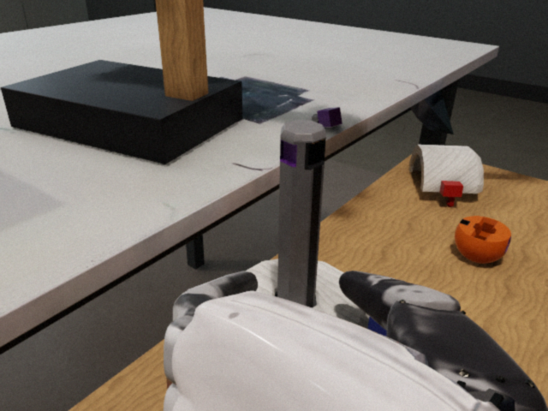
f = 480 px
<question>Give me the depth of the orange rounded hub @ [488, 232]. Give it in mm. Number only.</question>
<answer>456</answer>
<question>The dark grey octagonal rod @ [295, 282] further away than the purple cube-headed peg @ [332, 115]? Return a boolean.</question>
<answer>False</answer>
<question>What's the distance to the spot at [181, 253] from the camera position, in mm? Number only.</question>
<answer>1591</answer>
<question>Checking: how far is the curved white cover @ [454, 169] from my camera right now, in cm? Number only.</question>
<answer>53.1</answer>
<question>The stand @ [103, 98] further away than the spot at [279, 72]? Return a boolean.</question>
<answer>False</answer>
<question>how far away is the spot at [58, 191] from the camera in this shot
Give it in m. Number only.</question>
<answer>0.365</answer>
